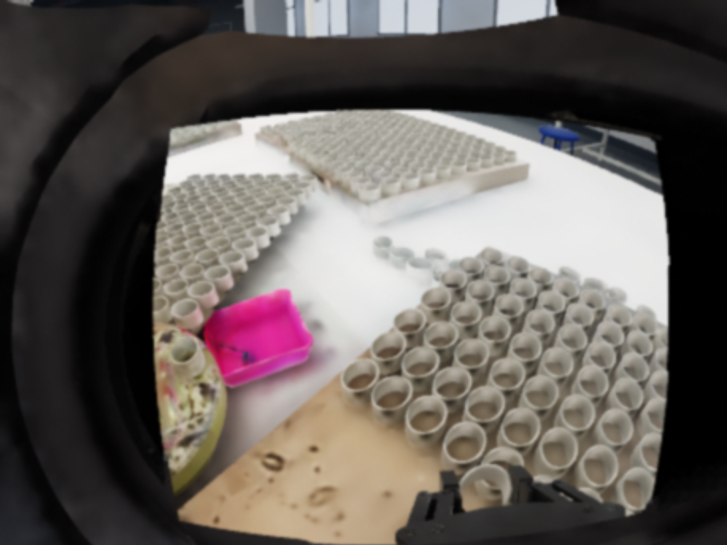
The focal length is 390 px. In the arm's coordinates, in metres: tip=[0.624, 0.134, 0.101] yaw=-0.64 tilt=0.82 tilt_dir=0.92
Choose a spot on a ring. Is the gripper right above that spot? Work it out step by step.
Ring: at (476, 434)
Going straight down, the gripper lands at: (467, 515)
Error right in the image ≈ 0.011 m
Error up in the image ≈ 0.058 m
Image right, in the arm's axes = (cos(yaw), sin(yaw)) = (cos(-0.64), sin(-0.64)) = (0.802, -0.597)
Image up, in the arm's axes = (-sin(yaw), cos(yaw)) = (0.597, 0.802)
Move = error right × image right + error up × image up = 0.011 × (0.802, -0.597) + 0.058 × (0.597, 0.802) = (0.043, 0.040) m
Goal = tip + move = (0.624, 0.134) + (0.043, 0.040) = (0.667, 0.174) m
Length of the move = √(0.043² + 0.040²) = 0.059 m
Lined up (within 0.02 m)? 0.059 ≥ 0.02, so no
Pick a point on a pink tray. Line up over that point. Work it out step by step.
Pink tray: at (286, 331)
Going straight down, the gripper lands at: (467, 515)
Error right in the image ≈ -0.164 m
Error up in the image ≈ 0.212 m
Image right, in the arm's axes = (cos(yaw), sin(yaw)) = (cos(-0.64), sin(-0.64)) = (0.802, -0.597)
Image up, in the arm's axes = (-sin(yaw), cos(yaw)) = (0.597, 0.802)
Move = error right × image right + error up × image up = -0.164 × (0.802, -0.597) + 0.212 × (0.597, 0.802) = (-0.005, 0.268) m
Goal = tip + move = (0.624, 0.134) + (-0.005, 0.268) = (0.619, 0.402) m
Length of the move = √((-0.005)² + 0.268²) = 0.268 m
Lined up before moving (within 0.02 m)? 0.268 ≥ 0.02, so no
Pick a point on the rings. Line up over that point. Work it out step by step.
Rings: at (545, 380)
Going straight down, the gripper lands at: (467, 515)
Error right in the image ≈ 0.073 m
Error up in the image ≈ 0.100 m
Image right, in the arm's axes = (cos(yaw), sin(yaw)) = (cos(-0.64), sin(-0.64)) = (0.802, -0.597)
Image up, in the arm's axes = (-sin(yaw), cos(yaw)) = (0.597, 0.802)
Move = error right × image right + error up × image up = 0.073 × (0.802, -0.597) + 0.100 × (0.597, 0.802) = (0.118, 0.037) m
Goal = tip + move = (0.624, 0.134) + (0.118, 0.037) = (0.742, 0.171) m
Length of the move = √(0.118² + 0.037²) = 0.124 m
Lined up before moving (within 0.02 m)? 0.124 ≥ 0.02, so no
